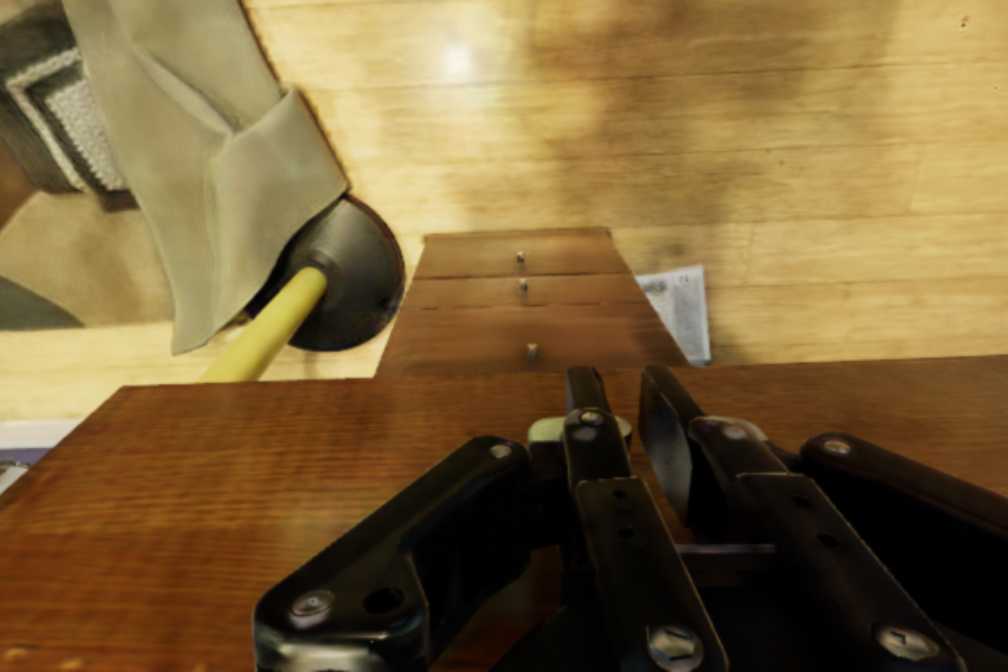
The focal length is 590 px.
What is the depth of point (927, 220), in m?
1.176
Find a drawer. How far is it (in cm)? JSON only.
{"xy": [573, 245], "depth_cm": 109.0}
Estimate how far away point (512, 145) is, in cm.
112.1
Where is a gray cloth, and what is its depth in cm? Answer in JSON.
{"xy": [226, 196], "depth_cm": 99.8}
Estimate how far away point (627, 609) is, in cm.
7.2
